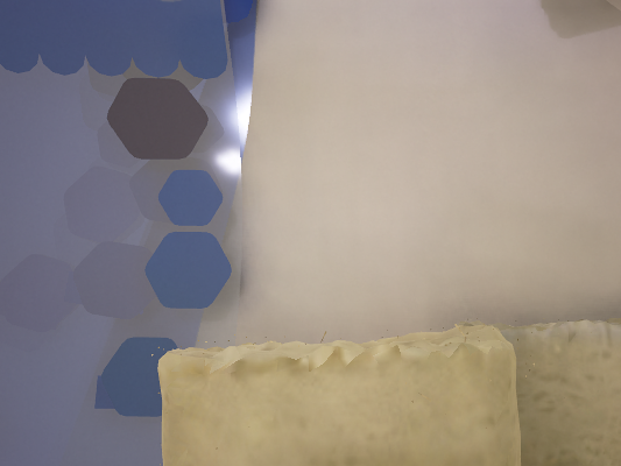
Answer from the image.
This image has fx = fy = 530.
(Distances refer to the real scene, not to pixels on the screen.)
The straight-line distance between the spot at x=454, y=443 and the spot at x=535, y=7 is 16.3 cm.
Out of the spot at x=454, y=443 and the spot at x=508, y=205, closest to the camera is the spot at x=454, y=443.
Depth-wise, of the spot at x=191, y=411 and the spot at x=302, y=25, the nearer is the spot at x=191, y=411.
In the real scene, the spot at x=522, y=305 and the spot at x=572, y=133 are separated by 6.1 cm, point to point.
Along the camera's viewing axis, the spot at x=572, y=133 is 17.5 cm out.
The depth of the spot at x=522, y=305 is 17.0 cm.
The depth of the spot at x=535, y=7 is 18.1 cm.
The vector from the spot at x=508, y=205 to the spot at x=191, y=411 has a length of 13.1 cm.
